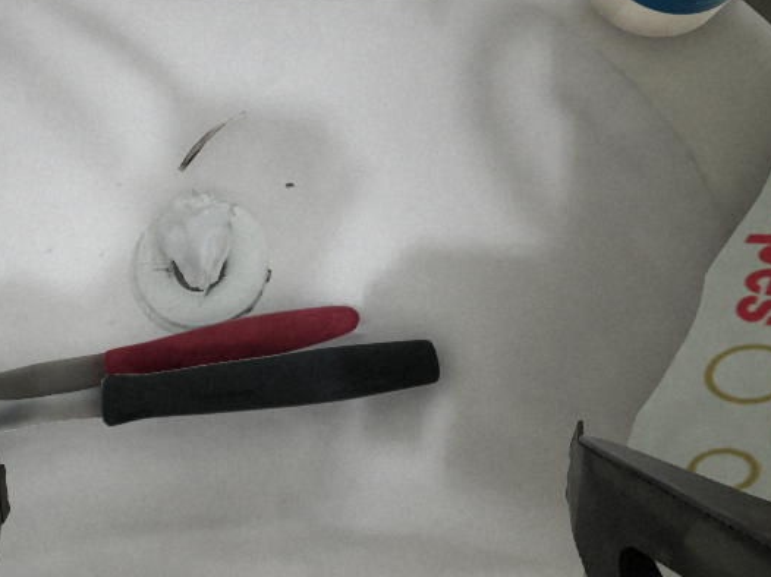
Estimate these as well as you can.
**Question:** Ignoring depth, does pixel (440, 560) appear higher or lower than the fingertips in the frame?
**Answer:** In the frame, pixel (440, 560) appears lower than the fingertips.

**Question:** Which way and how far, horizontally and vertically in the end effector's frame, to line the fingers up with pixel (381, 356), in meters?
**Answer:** The alignment correction needed for pixel (381, 356) in the gripper's own frame is 0.027 meters to the right and 0.044 meters down.

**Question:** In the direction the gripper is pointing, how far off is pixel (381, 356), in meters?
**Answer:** Something like 0.133 meters.

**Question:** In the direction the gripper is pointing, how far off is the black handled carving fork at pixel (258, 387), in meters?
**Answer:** Something like 0.121 meters.

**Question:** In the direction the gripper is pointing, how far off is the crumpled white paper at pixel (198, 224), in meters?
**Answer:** Something like 0.187 meters.

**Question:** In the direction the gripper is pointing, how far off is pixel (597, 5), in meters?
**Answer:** Something like 0.132 meters.

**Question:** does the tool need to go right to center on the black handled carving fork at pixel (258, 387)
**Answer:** no

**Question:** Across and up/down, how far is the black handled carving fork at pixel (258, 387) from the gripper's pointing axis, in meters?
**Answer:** It's 0.017 meters to the left and 0.050 meters down.

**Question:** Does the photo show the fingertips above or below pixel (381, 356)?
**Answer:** In the photo, the fingertips are below pixel (381, 356).

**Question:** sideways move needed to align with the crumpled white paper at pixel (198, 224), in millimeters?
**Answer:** I'd say 47 millimeters to the left.

